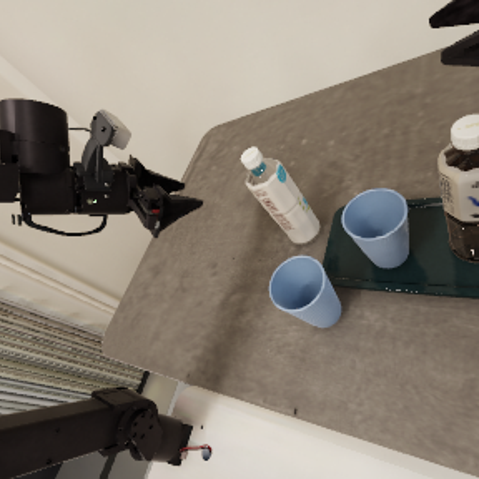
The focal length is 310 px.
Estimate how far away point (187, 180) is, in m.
0.948
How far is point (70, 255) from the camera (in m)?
1.216
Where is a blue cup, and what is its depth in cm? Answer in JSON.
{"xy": [310, 290], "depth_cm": 48.8}
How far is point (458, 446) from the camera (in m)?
0.326
